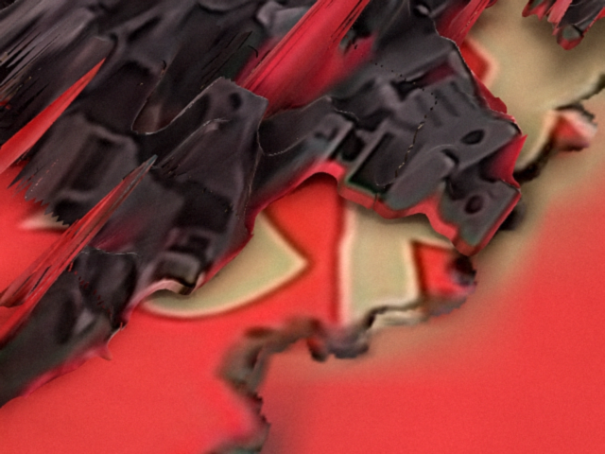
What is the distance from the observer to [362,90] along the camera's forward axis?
0.509 m

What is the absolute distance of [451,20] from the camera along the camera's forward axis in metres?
0.522

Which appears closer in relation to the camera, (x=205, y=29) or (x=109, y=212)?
(x=109, y=212)

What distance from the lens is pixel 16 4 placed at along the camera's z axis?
54.7 centimetres

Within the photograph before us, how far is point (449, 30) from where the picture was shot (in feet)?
1.711

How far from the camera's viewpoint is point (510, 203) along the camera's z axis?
0.480 meters

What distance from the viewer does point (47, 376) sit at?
0.506 metres

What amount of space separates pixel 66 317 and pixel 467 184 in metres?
0.109

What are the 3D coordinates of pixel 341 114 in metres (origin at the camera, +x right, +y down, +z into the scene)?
(0.010, -0.029, 0.506)

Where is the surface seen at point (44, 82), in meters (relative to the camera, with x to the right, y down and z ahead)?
(-0.069, -0.039, 0.526)

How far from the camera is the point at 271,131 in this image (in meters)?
0.519

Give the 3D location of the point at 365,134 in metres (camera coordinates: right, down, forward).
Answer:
(0.016, -0.024, 0.504)

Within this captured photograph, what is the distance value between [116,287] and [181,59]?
0.064 m

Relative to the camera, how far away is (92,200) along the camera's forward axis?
52.3cm

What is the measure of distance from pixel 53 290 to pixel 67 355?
17mm

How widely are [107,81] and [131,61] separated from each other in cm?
1.0

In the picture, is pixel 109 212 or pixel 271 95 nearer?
pixel 109 212

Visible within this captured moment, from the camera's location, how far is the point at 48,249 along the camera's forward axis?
0.495 meters

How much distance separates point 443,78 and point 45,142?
11.0 centimetres

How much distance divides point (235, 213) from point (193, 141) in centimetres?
2.1
